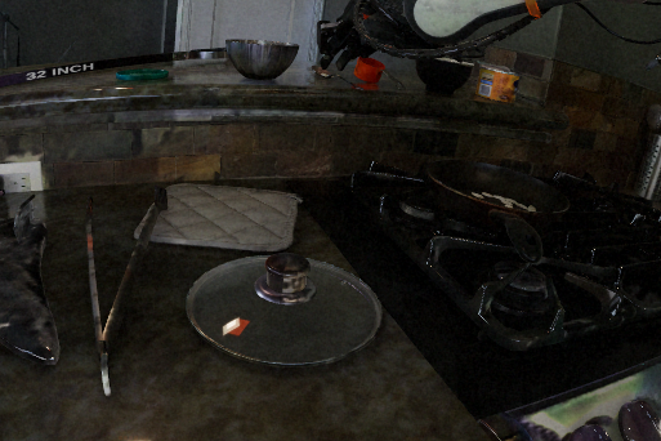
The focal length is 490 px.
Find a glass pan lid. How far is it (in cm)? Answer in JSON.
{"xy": [235, 310], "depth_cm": 42.6}
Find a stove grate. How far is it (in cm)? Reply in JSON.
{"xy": [607, 317], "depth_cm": 48.6}
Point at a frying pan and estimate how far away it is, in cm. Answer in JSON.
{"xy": [549, 201], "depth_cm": 66.0}
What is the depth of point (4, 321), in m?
0.342
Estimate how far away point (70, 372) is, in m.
0.343
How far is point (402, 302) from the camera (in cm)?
51.4
